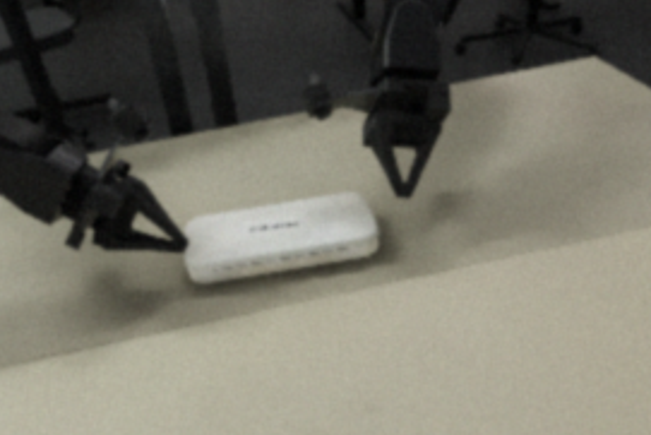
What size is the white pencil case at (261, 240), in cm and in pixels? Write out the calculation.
Physical size ≈ 20.1 cm
Edges: (185, 253), (376, 221)
Size in the image = √((376 − 185)² + (253 − 221)²) = 194 px
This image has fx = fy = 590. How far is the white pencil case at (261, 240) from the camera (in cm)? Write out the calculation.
Distance from the camera = focal length × physical size / size in the image = 590 × 20.1 / 194 = 61.1 cm
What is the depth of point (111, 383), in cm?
51.7
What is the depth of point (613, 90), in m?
0.821
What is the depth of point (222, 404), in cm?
48.5
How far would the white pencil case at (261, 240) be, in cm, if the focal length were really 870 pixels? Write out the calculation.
Distance from the camera = focal length × physical size / size in the image = 870 × 20.1 / 194 = 90.1 cm
